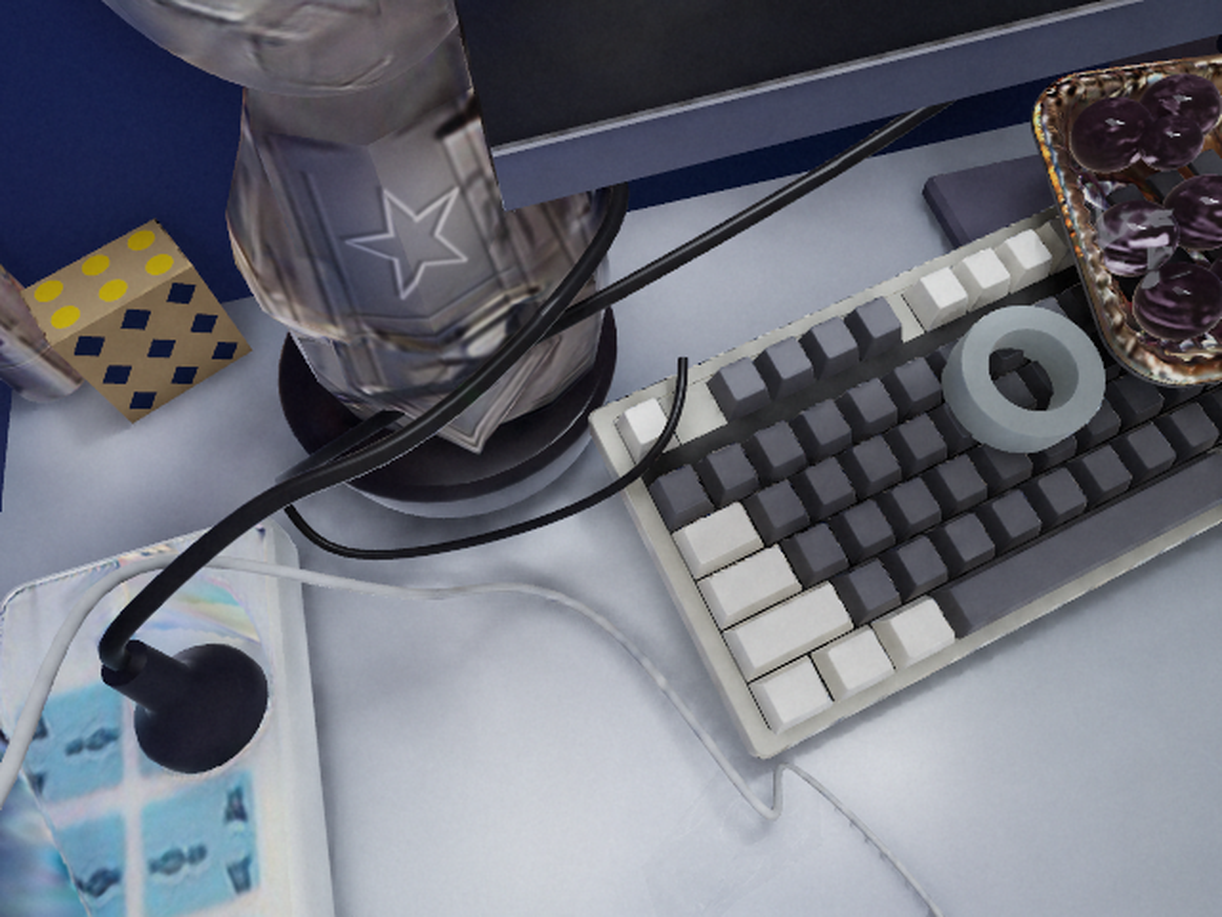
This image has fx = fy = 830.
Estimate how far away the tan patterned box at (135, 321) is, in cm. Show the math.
Actual span ≈ 6.0 cm
Edge pixels: (68, 362), (202, 281)
Span in pixels = √((202 - 68)² + (362 - 281)²) = 157 px
Distance from the camera = focal length × actual span / span in pixels = 830 × 6.0 / 157 = 31.7 cm
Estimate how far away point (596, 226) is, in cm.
26.2
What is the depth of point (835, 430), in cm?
29.5
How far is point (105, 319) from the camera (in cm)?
33.0
